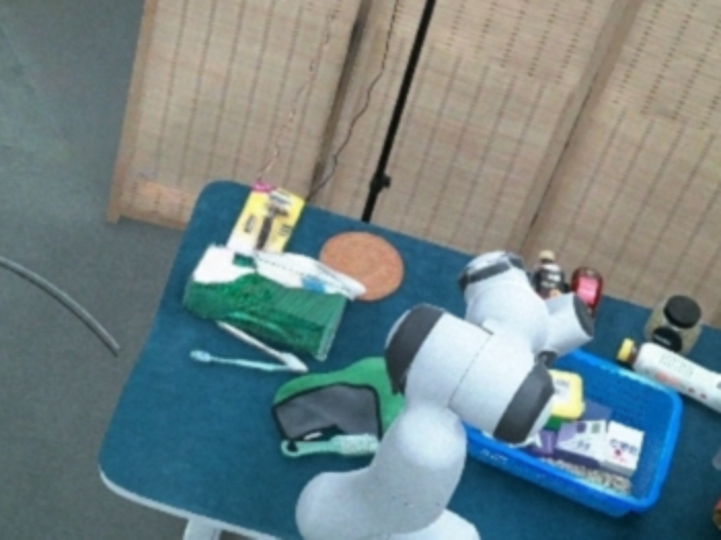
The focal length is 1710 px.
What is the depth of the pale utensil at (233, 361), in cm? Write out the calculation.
Actual size ≈ 16.6 cm
Edges: (191, 356), (289, 369)
Size in the image = √((289 - 191)² + (369 - 356)²) = 99 px
Distance from the camera = focal length · actual size / size in the image = 1710 · 16.6 / 99 = 286.7 cm
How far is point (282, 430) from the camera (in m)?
2.794
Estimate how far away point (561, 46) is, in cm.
341.6
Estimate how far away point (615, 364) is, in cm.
305.5
